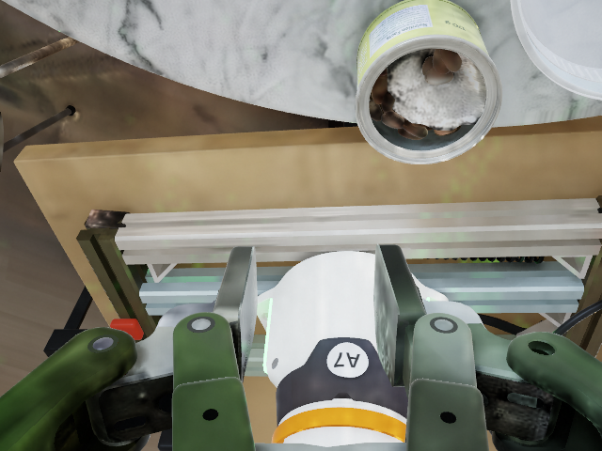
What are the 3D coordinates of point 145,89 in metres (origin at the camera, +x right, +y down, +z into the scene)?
(-0.363, -0.317, 1.240)

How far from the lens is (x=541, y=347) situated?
110mm

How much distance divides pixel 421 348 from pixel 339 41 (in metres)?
0.295

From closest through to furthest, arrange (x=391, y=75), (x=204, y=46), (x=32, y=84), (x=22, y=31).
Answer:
1. (x=391, y=75)
2. (x=204, y=46)
3. (x=22, y=31)
4. (x=32, y=84)

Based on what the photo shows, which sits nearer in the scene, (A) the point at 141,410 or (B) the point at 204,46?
(A) the point at 141,410

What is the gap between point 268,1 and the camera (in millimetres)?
344

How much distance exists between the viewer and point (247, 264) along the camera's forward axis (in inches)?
5.49

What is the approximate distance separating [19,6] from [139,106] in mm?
944

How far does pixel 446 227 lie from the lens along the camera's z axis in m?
0.456

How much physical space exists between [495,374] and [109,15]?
0.349m

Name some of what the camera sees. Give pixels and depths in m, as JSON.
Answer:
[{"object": "brown nut", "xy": [396, 119], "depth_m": 0.346}, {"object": "yellow-green tub", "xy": [399, 30], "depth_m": 0.309}]

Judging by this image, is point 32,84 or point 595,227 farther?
point 32,84

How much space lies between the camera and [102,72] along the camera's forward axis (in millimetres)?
1219

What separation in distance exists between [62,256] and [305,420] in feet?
4.887

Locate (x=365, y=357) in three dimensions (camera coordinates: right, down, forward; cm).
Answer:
(4.9, 10.1, 40.4)

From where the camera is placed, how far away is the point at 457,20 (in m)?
0.315

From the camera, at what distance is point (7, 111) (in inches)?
51.62

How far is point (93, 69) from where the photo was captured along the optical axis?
1214mm
